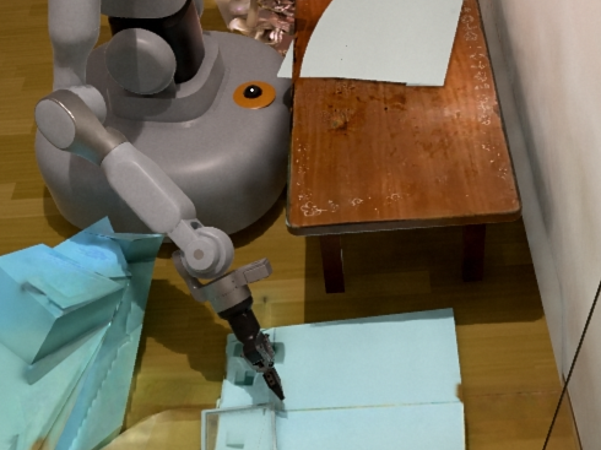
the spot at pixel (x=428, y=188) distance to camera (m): 1.73
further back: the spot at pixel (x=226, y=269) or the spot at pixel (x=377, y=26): spot at pixel (x=377, y=26)
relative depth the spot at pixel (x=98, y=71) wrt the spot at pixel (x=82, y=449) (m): 0.44
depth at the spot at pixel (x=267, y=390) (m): 1.81
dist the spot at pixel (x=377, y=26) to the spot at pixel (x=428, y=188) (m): 0.52
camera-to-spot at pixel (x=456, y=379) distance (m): 1.78
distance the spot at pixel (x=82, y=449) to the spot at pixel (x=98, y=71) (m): 0.89
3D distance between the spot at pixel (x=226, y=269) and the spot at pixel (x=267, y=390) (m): 0.27
